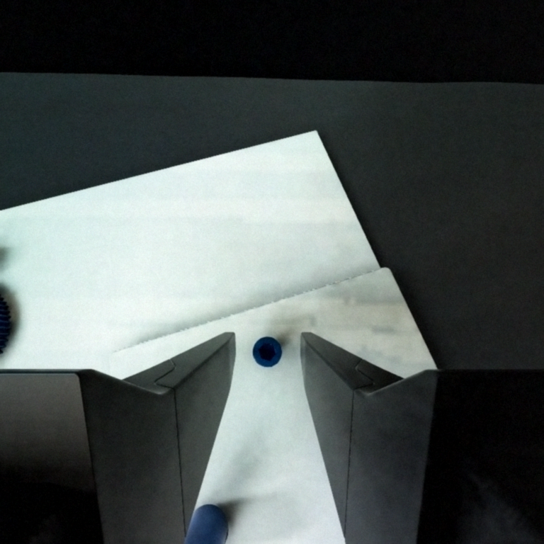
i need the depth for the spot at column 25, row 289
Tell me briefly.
Approximately 14.7 cm.
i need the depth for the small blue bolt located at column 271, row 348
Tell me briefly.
Approximately 11.4 cm.
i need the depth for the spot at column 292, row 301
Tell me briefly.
Approximately 13.0 cm.
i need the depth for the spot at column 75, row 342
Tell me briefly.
Approximately 13.8 cm.
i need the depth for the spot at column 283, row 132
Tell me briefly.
Approximately 18.9 cm.
